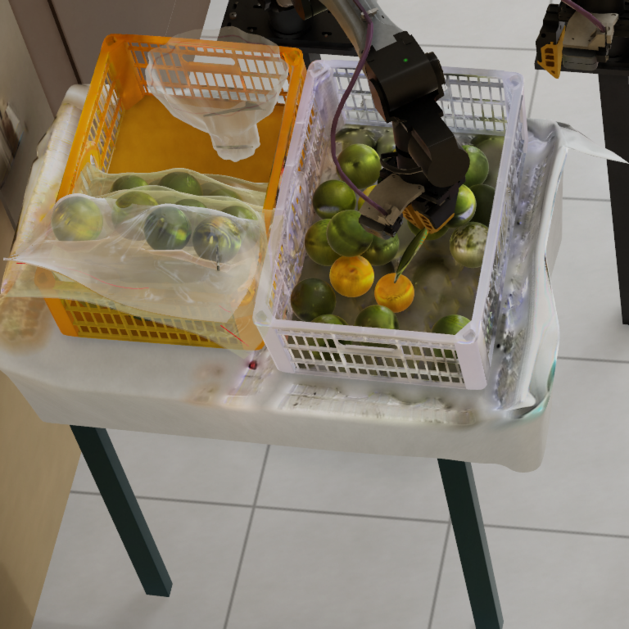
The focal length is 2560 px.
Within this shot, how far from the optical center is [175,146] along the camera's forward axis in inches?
140.30

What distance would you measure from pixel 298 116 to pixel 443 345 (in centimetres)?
40.7

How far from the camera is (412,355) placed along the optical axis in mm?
3225

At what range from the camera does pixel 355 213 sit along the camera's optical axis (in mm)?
3324

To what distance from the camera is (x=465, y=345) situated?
10.361 feet

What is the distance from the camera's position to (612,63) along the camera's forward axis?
138.61 inches

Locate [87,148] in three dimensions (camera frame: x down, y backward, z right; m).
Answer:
(-0.225, -3.470, -0.308)

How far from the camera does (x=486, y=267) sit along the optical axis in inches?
126.39

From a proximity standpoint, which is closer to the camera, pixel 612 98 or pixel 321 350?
pixel 321 350

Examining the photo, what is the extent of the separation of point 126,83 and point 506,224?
60.1 cm

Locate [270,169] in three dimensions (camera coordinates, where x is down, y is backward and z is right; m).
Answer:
(-0.199, -3.514, -0.060)

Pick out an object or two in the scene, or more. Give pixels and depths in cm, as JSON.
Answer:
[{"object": "orange citrus fruit", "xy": [350, 272], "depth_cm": 333.3}, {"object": "lime", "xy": [311, 306], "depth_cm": 332.0}, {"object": "translucent plastic bag", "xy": [244, 81], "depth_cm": 350.0}, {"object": "green leaf", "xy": [419, 238], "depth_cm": 327.9}]

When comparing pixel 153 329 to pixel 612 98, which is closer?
pixel 153 329

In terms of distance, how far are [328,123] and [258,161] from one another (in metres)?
0.112

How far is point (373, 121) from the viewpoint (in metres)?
3.516

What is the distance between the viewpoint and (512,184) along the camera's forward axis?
11.056 feet

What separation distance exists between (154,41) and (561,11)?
0.664 metres
